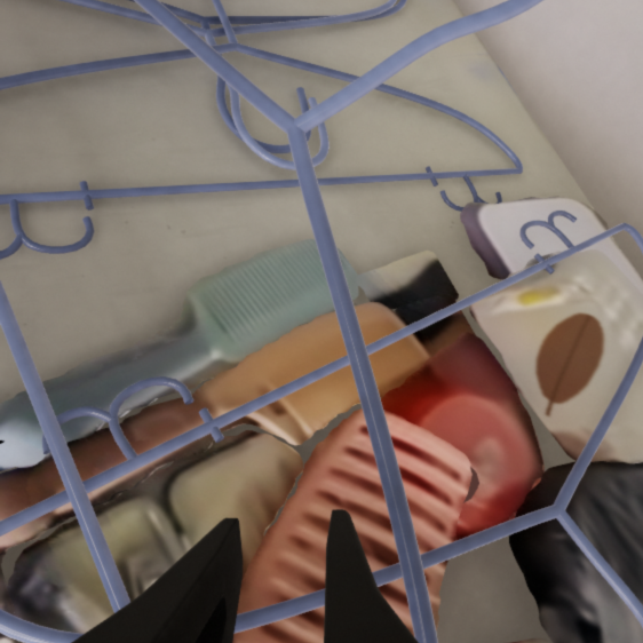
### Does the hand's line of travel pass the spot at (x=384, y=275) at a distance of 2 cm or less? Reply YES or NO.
NO.

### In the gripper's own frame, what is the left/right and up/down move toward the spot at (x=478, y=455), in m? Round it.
The alignment correction needed for the spot at (x=478, y=455) in the tool frame is 0.07 m to the right and 0.09 m down.

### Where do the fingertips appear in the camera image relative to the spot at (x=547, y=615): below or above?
The fingertips appear above the spot at (x=547, y=615) in the camera image.

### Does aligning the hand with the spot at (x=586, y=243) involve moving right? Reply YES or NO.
YES.

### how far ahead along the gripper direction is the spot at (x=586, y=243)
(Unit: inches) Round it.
Something like 11 in.

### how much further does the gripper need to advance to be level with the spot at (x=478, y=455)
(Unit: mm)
Estimated 152 mm.

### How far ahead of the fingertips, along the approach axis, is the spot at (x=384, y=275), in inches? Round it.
Roughly 9 in.

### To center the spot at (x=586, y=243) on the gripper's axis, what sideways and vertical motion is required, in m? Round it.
The gripper should go 0.16 m to the right and 0.02 m down.

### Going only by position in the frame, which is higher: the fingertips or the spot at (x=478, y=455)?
The spot at (x=478, y=455) is higher in the frame.

